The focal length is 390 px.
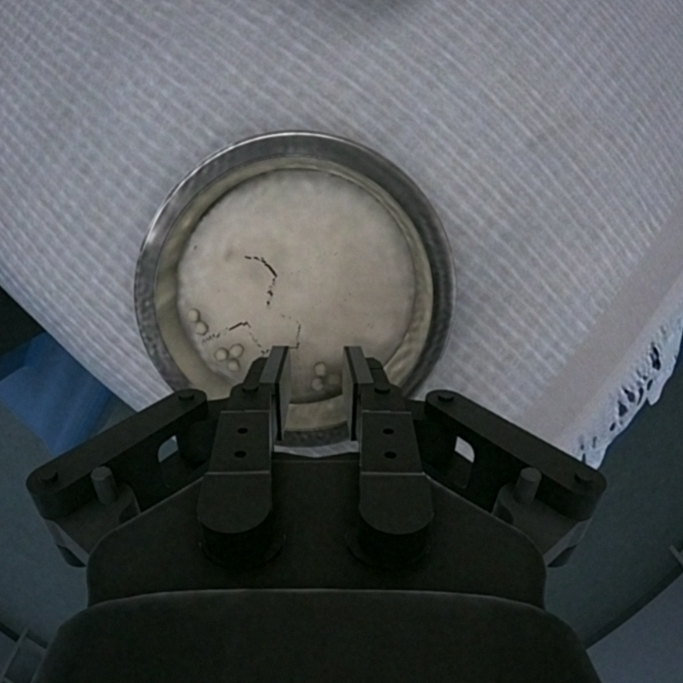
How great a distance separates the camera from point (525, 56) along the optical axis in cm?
15.2

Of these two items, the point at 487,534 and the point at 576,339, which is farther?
the point at 576,339

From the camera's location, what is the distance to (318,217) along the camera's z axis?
0.513 feet

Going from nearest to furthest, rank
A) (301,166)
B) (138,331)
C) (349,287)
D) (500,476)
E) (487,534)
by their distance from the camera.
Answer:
(487,534)
(500,476)
(301,166)
(349,287)
(138,331)

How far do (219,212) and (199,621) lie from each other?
0.156 metres

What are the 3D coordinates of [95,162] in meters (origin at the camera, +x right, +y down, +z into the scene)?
(-0.130, -0.094, 0.161)

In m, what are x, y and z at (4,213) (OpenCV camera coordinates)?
(-0.205, -0.075, 0.164)

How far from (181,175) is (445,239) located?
0.423 ft

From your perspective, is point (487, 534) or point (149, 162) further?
point (149, 162)

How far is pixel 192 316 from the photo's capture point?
0.164 meters

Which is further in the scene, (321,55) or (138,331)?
(138,331)

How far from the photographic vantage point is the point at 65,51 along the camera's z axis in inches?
5.33

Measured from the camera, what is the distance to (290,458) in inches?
3.38

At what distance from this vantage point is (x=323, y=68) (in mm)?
154

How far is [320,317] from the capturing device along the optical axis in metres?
0.171

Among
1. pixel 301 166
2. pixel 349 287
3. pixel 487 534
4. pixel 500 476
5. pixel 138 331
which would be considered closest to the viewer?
pixel 487 534

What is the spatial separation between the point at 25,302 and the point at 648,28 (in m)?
0.447

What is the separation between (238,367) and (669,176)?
0.289 m

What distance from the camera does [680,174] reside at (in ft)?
0.571

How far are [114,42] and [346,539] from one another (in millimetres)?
241

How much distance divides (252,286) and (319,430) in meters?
0.071

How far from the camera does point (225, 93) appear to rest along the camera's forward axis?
0.510 feet

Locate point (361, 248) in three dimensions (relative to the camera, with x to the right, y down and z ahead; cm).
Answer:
(0.9, -3.9, 16.2)
